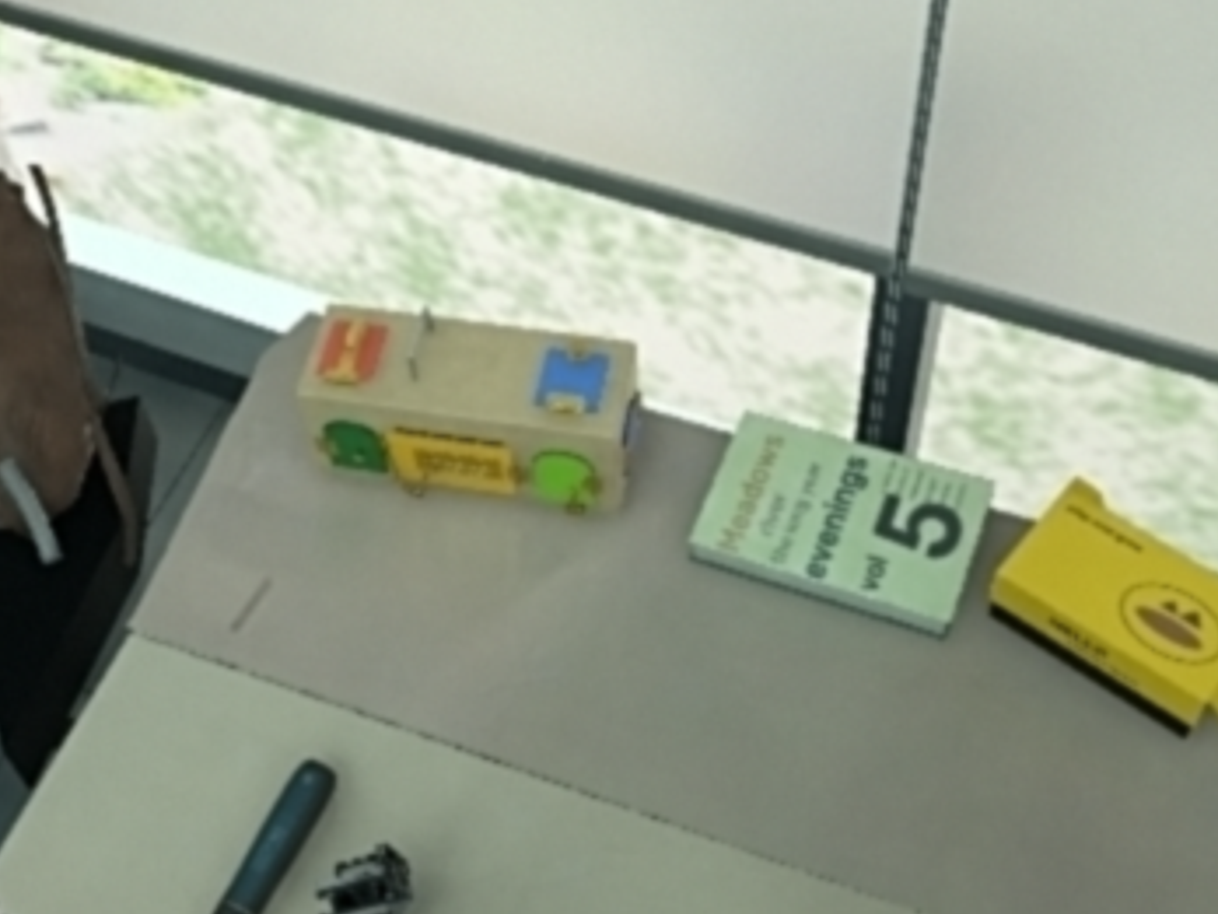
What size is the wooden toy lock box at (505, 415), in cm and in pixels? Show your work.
Real size ≈ 32.1 cm
Endpoints: (301, 380), (636, 438)
Apparent size = √((636 - 301)² + (438 - 380)²) = 340 px
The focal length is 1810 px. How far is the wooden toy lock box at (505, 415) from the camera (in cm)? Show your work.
Distance from the camera = focal length × real size / apparent size = 1810 × 32.1 / 340 = 170.9 cm
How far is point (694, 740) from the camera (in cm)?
160.6
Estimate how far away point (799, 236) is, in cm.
192.1
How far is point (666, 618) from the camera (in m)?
1.680
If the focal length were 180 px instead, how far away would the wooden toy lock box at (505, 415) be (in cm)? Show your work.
Distance from the camera = focal length × real size / apparent size = 180 × 32.1 / 340 = 17.0 cm
